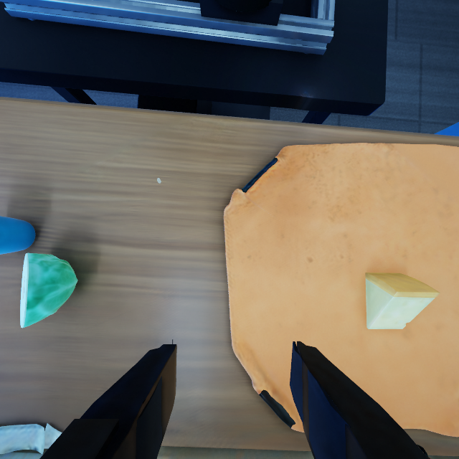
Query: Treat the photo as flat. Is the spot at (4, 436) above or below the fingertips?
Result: below
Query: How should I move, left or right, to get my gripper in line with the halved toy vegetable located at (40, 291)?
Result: left
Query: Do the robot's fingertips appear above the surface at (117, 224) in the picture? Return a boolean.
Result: false
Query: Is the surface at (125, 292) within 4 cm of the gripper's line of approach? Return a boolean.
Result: false
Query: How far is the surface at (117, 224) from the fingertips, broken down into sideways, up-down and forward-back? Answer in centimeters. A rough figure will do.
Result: 12 cm to the left / 8 cm up / 9 cm forward
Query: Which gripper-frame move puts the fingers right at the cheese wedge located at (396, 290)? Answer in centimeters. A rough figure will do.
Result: 14 cm to the right / 2 cm up / 6 cm forward
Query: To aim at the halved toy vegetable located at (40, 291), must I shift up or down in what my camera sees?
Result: up
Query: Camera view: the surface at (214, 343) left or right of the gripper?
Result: left
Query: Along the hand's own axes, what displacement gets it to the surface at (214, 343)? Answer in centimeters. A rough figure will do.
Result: 2 cm to the left / 5 cm down / 9 cm forward
